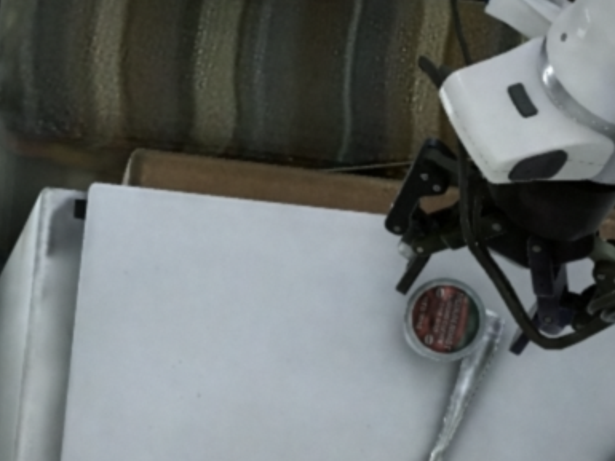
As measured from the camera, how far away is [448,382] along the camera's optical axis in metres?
1.581

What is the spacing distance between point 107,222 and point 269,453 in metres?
0.170

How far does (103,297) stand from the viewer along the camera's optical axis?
156.2 cm

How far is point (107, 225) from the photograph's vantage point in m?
1.569

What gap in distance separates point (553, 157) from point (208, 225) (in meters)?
0.293

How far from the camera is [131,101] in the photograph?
162.9 cm

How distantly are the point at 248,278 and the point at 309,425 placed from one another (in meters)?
0.096

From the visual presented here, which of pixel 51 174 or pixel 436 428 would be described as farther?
pixel 51 174

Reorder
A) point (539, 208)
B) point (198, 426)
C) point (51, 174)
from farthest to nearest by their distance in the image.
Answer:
point (51, 174) → point (198, 426) → point (539, 208)

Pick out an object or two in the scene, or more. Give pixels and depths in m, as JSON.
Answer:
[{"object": "coffee pod", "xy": [457, 315], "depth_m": 1.542}]

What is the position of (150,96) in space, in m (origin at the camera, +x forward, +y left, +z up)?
(1.630, 0.098, 0.084)

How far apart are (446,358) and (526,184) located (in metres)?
0.167

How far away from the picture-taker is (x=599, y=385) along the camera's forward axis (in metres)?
1.593

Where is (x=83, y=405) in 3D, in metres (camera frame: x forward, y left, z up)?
(1.551, 0.134, -0.105)

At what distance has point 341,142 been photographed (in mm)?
1649

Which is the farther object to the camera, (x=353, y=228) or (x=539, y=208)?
(x=353, y=228)

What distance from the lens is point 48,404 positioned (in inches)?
62.03

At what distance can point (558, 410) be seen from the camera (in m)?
1.587
